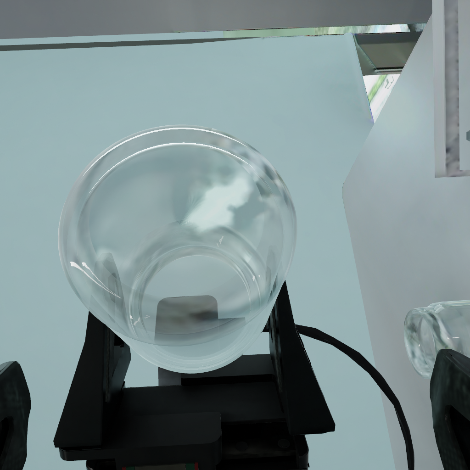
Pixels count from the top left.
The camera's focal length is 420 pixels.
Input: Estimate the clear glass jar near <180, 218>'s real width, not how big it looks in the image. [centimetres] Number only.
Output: 7.9
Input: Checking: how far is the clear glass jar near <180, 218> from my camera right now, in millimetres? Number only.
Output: 136
